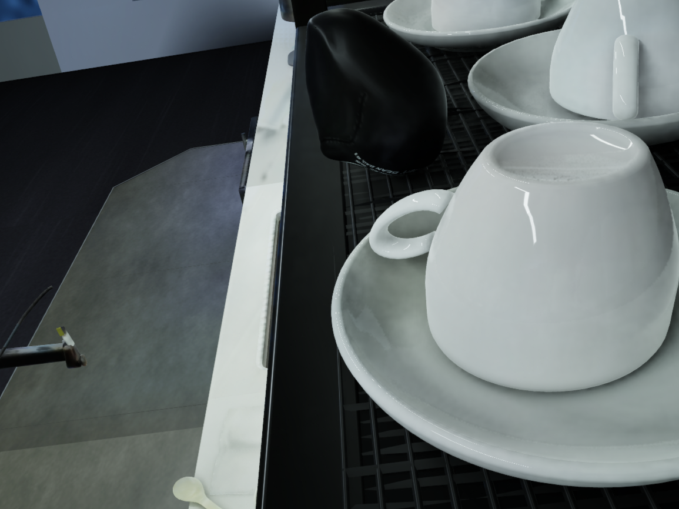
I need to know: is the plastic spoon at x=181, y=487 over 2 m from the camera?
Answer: no
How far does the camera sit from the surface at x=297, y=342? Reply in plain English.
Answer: From the viewpoint of this photo, the surface at x=297, y=342 is 0.200 m away.
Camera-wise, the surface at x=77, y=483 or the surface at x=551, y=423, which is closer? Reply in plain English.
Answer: In this photo, of the surface at x=77, y=483 and the surface at x=551, y=423, the one closer to the camera is the surface at x=551, y=423.
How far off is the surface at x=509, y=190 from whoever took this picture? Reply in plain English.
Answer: The surface at x=509, y=190 lies at roughly 0.147 m from the camera.
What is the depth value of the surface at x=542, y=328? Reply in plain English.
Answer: The range from the camera to the surface at x=542, y=328 is 0.148 m.
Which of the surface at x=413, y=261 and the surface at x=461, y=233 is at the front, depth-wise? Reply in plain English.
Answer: Depth-wise, of the surface at x=413, y=261 and the surface at x=461, y=233, the nearer is the surface at x=461, y=233.
